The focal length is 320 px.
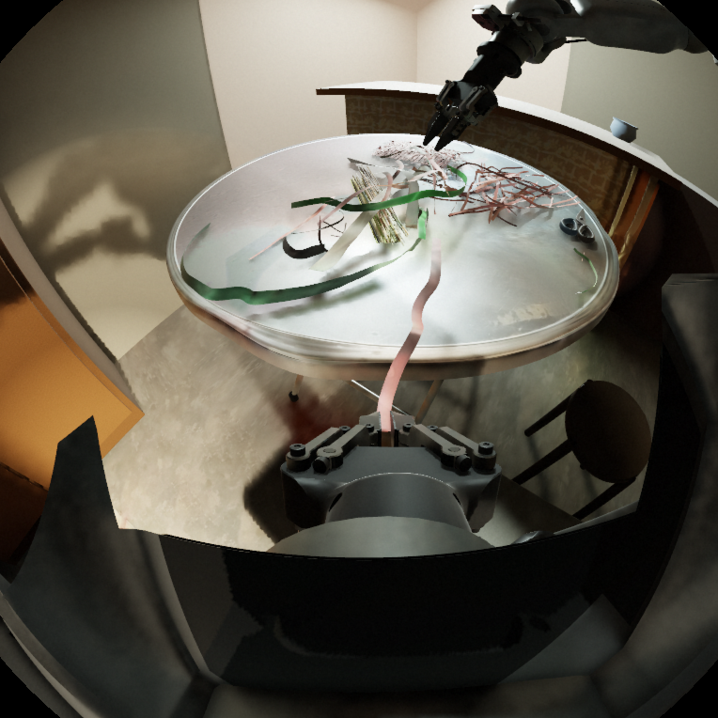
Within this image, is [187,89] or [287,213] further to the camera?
[187,89]

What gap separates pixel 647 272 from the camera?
1194 millimetres

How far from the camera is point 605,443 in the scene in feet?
2.018

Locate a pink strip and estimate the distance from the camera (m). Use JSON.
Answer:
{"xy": [435, 254], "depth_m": 0.346}

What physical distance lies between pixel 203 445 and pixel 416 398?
2.838ft

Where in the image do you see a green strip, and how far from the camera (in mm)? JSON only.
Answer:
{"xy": [195, 286], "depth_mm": 425}

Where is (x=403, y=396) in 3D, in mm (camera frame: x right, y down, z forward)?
(174, 145, 1243)

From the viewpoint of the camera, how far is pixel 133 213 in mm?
1146

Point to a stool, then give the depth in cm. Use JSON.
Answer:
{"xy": [610, 453], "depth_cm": 59.7}

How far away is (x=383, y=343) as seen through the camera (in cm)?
36.8

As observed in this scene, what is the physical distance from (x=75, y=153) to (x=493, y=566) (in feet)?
5.331

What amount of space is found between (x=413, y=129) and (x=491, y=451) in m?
1.794

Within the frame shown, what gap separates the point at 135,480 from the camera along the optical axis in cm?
103.1

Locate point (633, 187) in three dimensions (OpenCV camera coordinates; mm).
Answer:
(1149, -719, 857)

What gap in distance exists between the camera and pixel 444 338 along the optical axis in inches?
14.53

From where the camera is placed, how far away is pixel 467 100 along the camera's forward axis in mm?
319

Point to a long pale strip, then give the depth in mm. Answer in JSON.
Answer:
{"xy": [355, 226], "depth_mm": 468}

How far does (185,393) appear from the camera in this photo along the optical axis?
4.221ft

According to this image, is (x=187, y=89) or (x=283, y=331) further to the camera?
(x=187, y=89)

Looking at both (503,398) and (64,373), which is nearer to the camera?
(64,373)

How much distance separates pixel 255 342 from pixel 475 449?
12.37 inches
